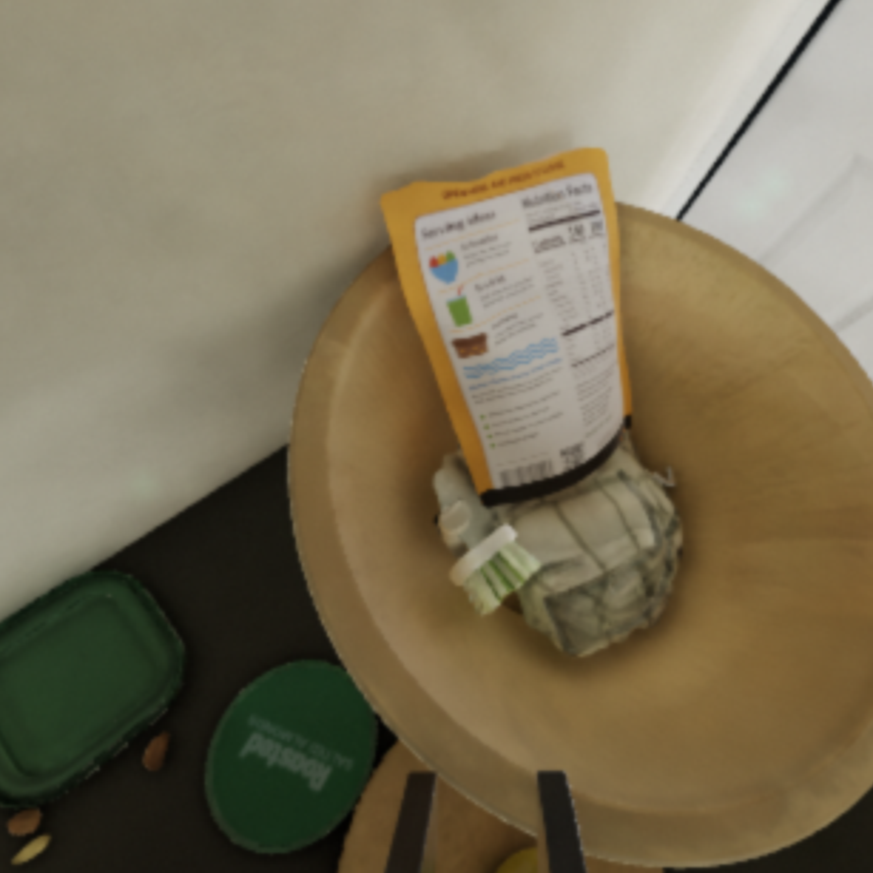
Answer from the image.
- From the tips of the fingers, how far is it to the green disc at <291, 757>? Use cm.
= 20.0
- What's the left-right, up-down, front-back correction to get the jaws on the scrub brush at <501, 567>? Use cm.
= right: 0.5, then up: 2.5, then forward: 10.0
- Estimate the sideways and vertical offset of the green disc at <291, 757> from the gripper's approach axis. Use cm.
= left: 11.1, then down: 9.5
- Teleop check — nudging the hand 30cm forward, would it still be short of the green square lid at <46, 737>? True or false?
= false
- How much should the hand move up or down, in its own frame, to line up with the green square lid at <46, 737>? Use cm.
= down: 7.2
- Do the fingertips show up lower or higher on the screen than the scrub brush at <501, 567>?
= lower
